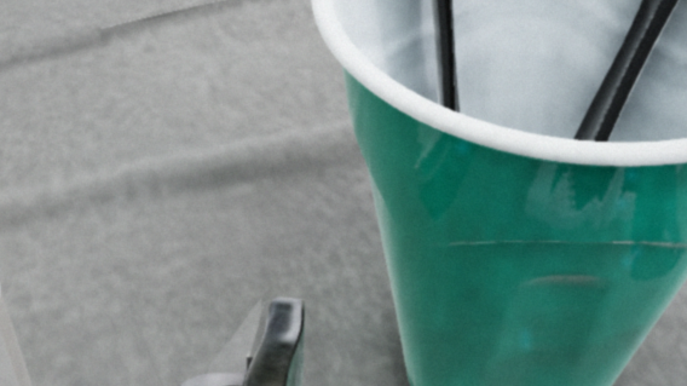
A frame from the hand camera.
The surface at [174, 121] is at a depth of 302mm.
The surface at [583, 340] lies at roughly 167mm from the camera.
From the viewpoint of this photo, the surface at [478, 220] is 134mm away.
